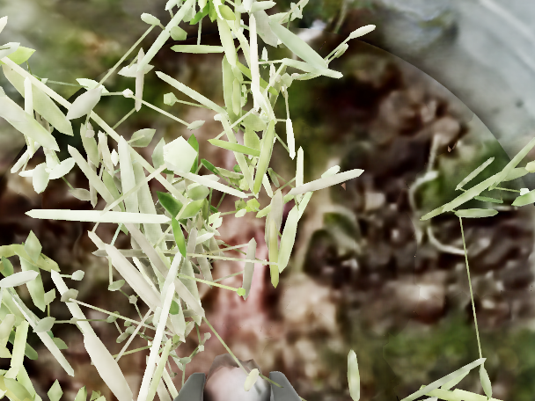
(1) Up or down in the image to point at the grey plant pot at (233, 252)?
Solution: up
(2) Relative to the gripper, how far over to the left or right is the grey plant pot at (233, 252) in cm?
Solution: left 0.1 cm
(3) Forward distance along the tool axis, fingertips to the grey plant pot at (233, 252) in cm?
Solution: 3.9 cm
